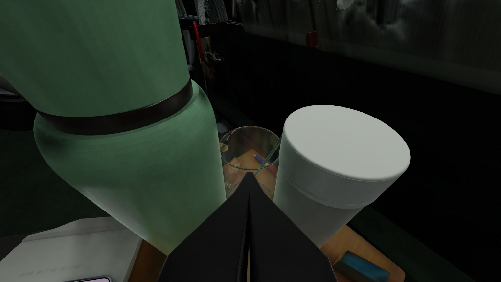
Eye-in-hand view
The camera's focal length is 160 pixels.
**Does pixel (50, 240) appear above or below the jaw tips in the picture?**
In the picture, pixel (50, 240) is below the jaw tips.

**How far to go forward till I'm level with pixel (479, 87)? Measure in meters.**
Estimated 0.112 m.

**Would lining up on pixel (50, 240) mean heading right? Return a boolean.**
False

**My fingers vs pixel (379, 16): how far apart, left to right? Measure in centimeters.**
Looks like 19.0 cm right.

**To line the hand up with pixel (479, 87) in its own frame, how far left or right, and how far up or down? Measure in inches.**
Shift 10.8 in right and 1.8 in up.

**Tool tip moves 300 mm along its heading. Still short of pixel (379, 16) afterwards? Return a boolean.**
False

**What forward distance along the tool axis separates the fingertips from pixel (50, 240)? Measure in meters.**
Roughly 0.030 m.

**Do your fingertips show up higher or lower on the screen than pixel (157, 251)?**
The fingertips are higher in the shot.

